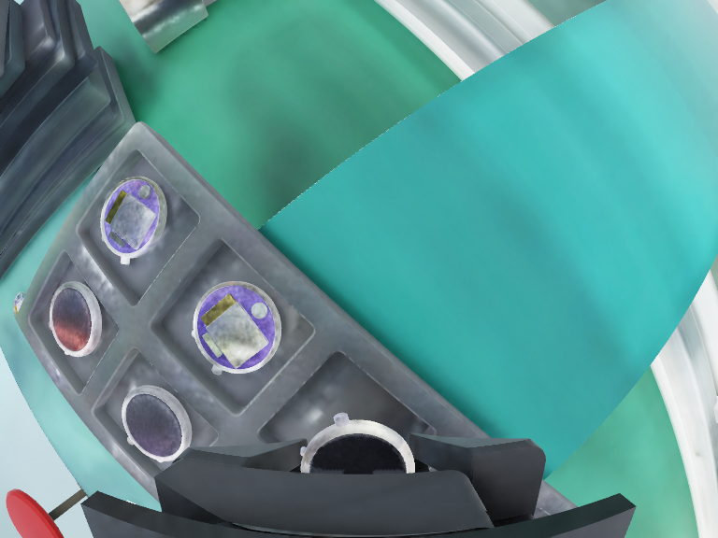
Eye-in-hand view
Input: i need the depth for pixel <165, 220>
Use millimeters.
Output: 163 mm
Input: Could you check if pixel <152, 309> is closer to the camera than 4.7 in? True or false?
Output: False
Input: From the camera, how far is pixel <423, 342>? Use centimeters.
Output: 17.8 cm
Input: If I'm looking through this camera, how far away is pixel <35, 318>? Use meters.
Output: 0.157 m
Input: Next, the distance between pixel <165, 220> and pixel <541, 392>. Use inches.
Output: 9.2 in
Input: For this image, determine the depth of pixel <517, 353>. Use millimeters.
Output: 179 mm
